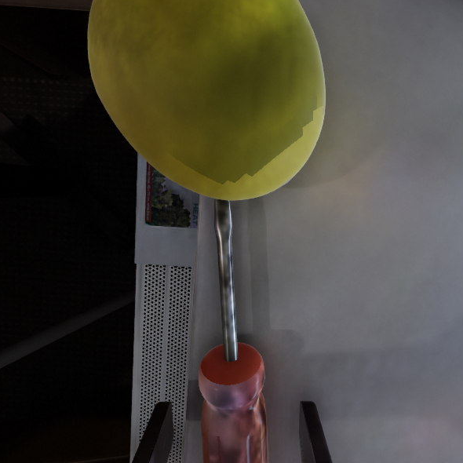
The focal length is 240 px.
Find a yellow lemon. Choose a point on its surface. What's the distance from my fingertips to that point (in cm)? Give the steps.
Where the fingertips would meet: pixel (236, 409), depth ≈ 11.6 cm
Yellow lemon: pixel (232, 129), depth ≈ 5.5 cm
Forward = object depth - fingertip depth = 5.5 - 11.6 = -6.1 cm
Right of the fingertips ≈ 0.2 cm
Down from the fingertips ≈ -11.7 cm
Straight-line distance = √(forward² + right² + down²) = √((-6.1)² + 0.2² + (-11.7)²) = 13.2 cm
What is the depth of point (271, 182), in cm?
7.0
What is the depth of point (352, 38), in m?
0.11
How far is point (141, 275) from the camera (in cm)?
29.0
